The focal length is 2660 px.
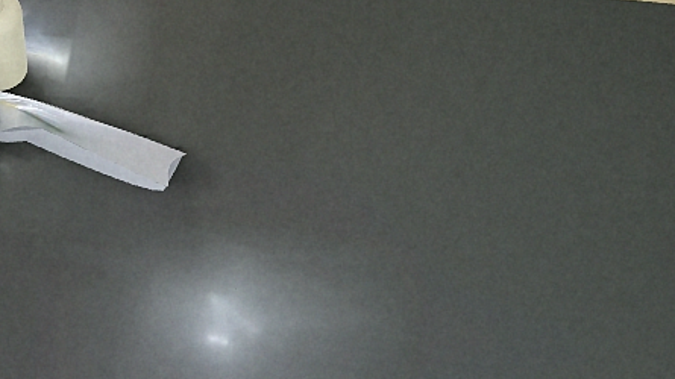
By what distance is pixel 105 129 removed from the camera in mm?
4366

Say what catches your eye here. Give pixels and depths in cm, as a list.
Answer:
- plastic bag [76,137]: 430.7 cm

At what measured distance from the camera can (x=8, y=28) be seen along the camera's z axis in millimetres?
4336

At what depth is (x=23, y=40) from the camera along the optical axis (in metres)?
4.41

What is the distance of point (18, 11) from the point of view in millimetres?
4354
